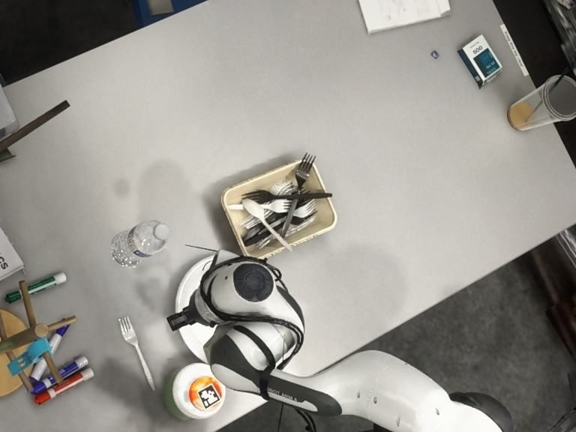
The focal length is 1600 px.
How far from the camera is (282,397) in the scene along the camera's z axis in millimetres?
2635

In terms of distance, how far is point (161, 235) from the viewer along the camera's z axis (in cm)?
286.2

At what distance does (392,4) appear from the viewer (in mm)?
3390

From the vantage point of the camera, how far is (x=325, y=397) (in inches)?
101.71

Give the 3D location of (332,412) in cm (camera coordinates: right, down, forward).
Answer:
(7.2, 31.8, 259.5)

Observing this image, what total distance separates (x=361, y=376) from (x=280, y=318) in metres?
0.202

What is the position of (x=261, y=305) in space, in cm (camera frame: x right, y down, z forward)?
(-4.4, 15.0, 267.1)

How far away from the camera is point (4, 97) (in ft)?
9.795

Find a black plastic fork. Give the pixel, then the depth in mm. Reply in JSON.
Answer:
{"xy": [265, 196], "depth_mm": 3166}

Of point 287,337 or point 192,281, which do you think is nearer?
point 287,337

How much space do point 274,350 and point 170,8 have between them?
2.877 feet

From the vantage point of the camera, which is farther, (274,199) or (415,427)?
(274,199)

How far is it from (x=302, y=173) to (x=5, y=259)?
0.630m

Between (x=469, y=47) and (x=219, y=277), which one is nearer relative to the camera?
(x=219, y=277)

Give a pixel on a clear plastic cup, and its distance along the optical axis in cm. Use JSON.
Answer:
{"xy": [521, 118], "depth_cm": 341.3}

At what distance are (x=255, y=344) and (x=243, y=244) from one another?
17.46 inches

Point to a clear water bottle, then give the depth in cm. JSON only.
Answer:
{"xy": [139, 238], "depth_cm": 288.9}

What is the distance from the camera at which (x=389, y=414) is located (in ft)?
8.320

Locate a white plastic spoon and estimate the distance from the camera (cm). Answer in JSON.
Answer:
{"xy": [250, 207], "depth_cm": 313.7}

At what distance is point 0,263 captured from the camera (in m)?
2.898

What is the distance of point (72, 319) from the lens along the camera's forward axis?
2.700 m
